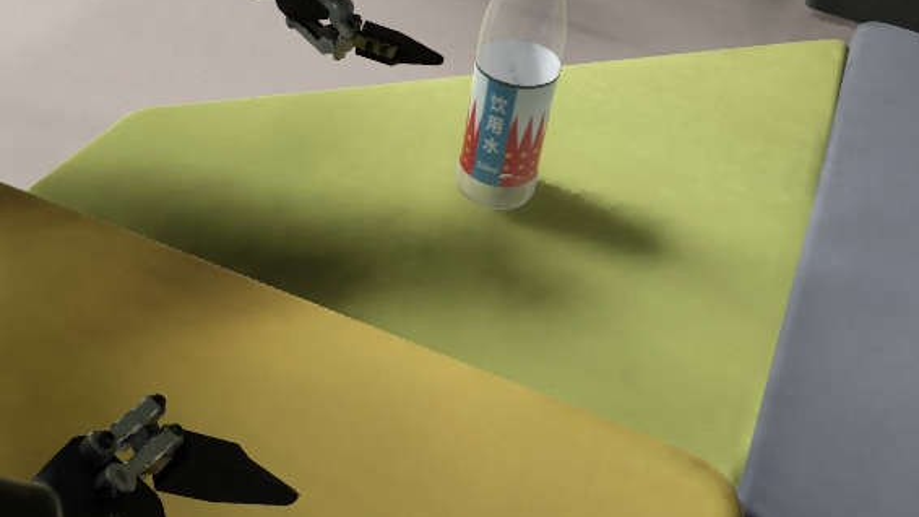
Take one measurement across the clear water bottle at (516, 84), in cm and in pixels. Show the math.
Real size ≈ 6.2 cm
Opposite edges: (474, 76), (554, 92)
Apparent size = sqrt((554 - 474)^2 + (92 - 76)^2) = 82 px
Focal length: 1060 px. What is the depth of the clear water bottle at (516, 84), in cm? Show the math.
Depth = focal length * real size / apparent size = 1060 * 6.2 / 82 = 80.1 cm
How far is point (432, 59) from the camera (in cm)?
72.4
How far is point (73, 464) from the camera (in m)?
0.328
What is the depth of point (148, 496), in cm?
34.2
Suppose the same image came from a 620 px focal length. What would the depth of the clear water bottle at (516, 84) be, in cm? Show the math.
Depth = focal length * real size / apparent size = 620 * 6.2 / 82 = 46.9 cm
